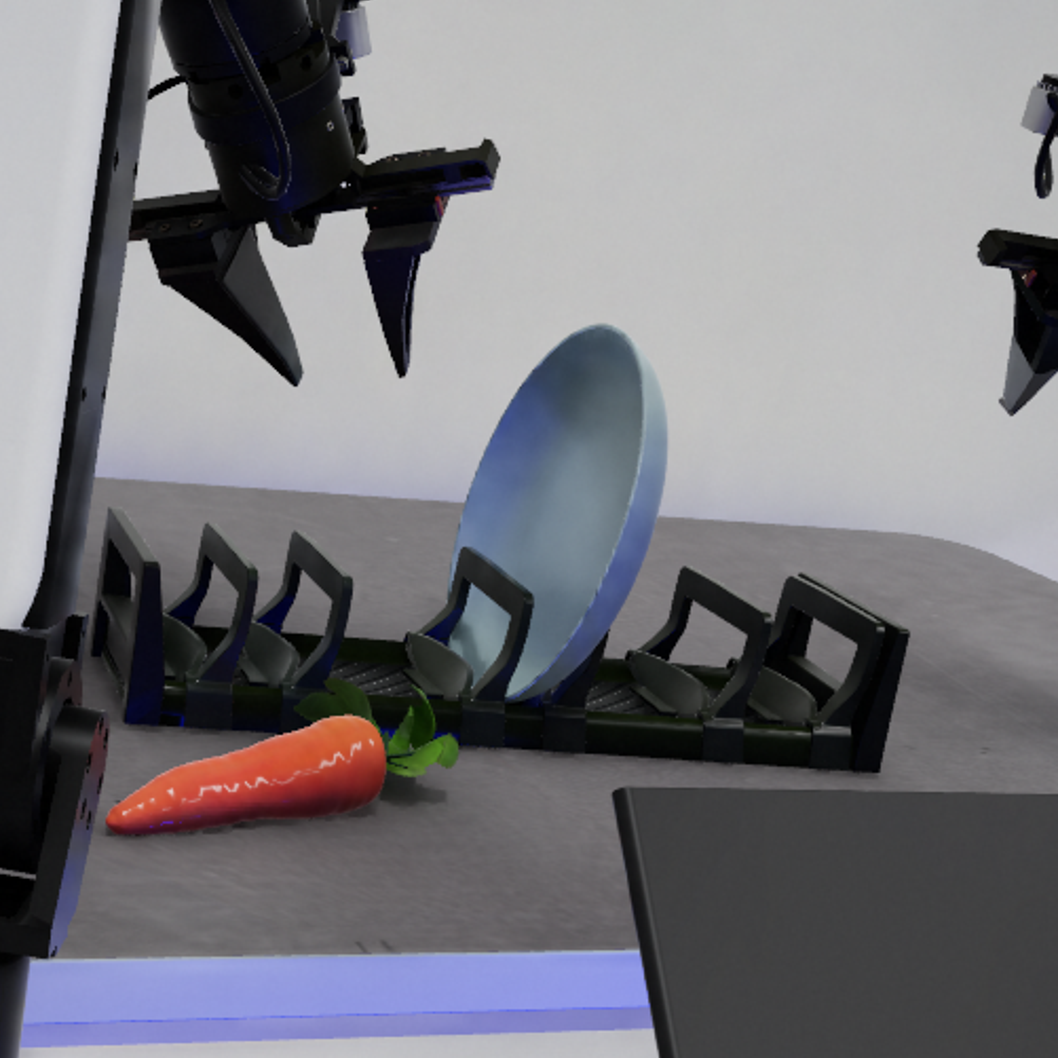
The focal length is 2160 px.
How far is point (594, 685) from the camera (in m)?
1.165
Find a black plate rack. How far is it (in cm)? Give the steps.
Location: (165, 685)
Edge pixels: (93, 612), (897, 689)
Span in the image = sqrt((897 - 93)**2 + (689 - 612)**2) = 808 px
Physical span ~ 40.9 cm
Depth = focal length * physical span / span in the image = 2160 * 40.9 / 808 = 109.3 cm
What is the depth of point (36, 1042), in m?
1.652
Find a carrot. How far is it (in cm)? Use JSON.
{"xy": [332, 759], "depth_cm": 91.8}
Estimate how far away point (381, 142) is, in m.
1.505
